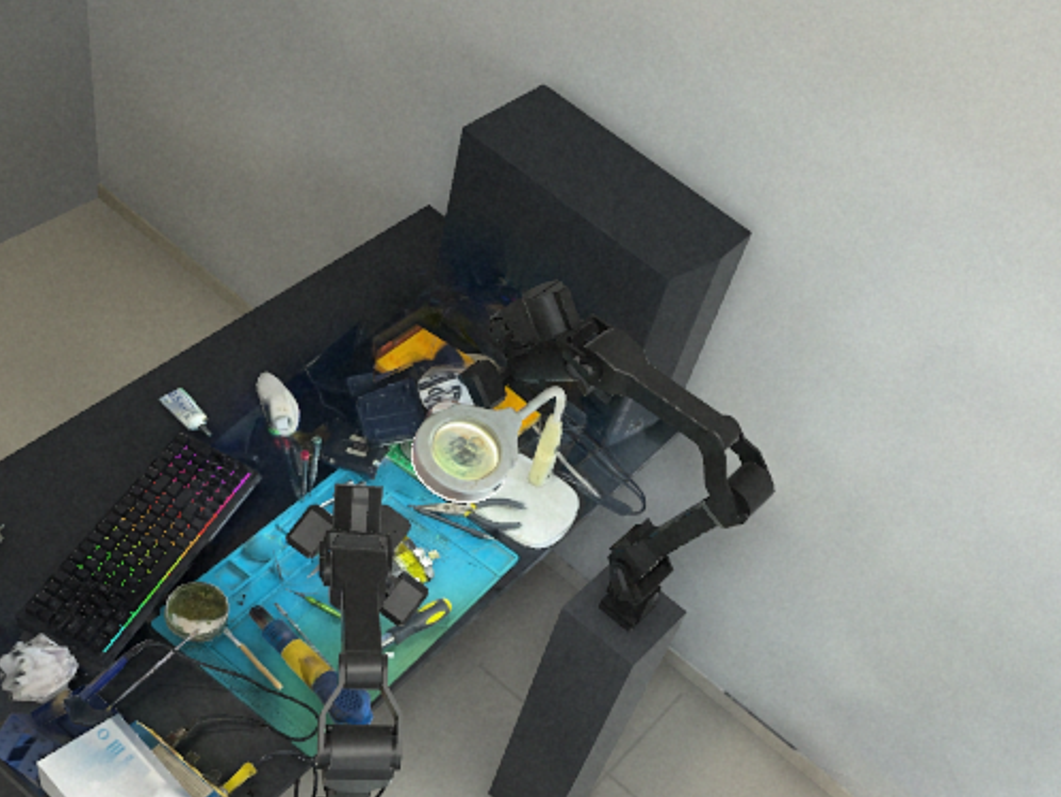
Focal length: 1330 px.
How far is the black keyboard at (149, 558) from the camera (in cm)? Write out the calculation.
True size ≈ 13.1 cm
Edge pixels: (101, 520), (176, 580)
Size in pixels = sqrt((176 - 101)^2 + (580 - 520)^2) = 96 px
Depth = focal length * true size / size in pixels = 1330 * 13.1 / 96 = 181.5 cm
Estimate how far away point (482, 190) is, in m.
2.02
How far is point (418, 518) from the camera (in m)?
2.01
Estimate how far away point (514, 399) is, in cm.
216.2
